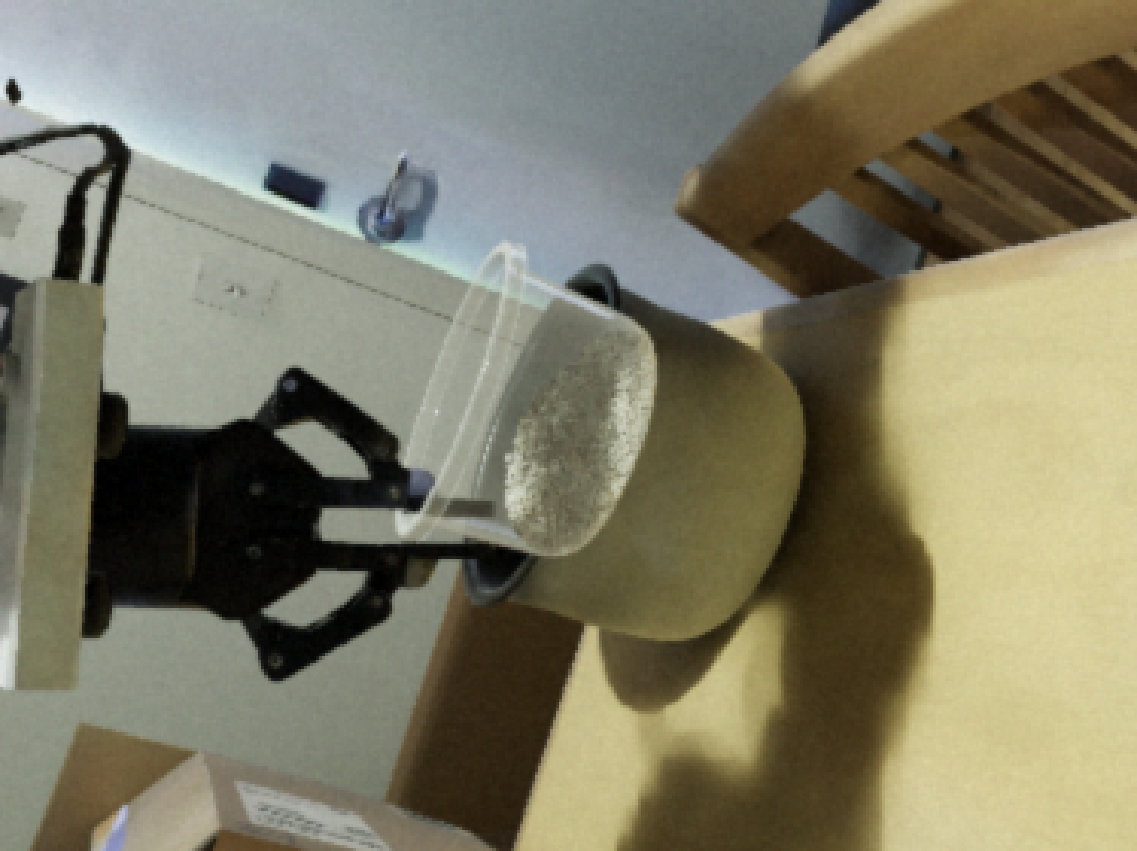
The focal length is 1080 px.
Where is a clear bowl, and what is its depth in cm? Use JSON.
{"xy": [536, 417], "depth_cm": 42.6}
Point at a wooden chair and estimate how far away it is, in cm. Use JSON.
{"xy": [864, 117], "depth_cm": 60.8}
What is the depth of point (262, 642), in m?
0.440
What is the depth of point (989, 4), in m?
0.481
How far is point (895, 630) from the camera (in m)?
0.538
